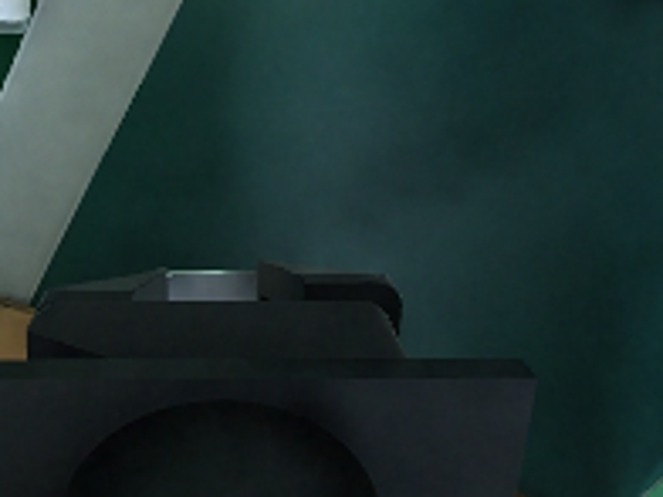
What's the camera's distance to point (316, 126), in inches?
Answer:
It's roughly 9 inches from the lens.
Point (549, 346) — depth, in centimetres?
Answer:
31 centimetres.
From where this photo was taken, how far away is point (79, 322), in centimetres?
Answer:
Around 12 centimetres.
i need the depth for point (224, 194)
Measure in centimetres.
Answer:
That's 24 centimetres.
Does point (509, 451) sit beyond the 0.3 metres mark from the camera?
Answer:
no
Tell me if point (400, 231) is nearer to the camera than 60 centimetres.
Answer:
yes
